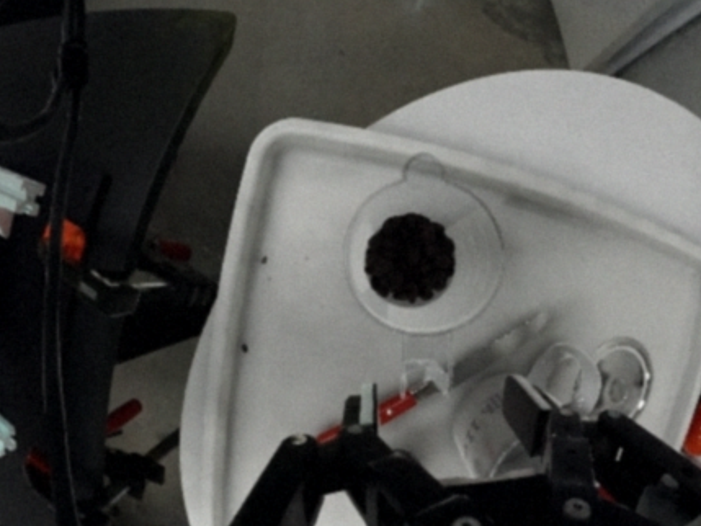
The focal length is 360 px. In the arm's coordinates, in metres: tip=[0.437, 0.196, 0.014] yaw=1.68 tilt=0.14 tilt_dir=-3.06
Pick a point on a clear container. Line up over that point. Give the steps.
Clear container: pixel (466, 214)
Where the gripper would land: (422, 363)
Error right in the image ≈ 0.024 m
Error up in the image ≈ 0.091 m
Image right, in the arm's axes = (cos(yaw), sin(yaw)) = (cos(1.68), sin(1.68)) = (-0.109, 0.994)
Image up, in the arm's axes = (-sin(yaw), cos(yaw)) = (-0.994, -0.109)
Move = error right × image right + error up × image up = 0.024 × (-0.109, 0.994) + 0.091 × (-0.994, -0.109) = (-0.093, 0.014) m
Target = tip + move = (0.437, 0.196) + (-0.093, 0.014) = (0.344, 0.210) m
Distance to move = √((-0.093)² + 0.014²) = 0.094 m
Lined up already (within 0.02 m)? 0.094 ≥ 0.02, so no
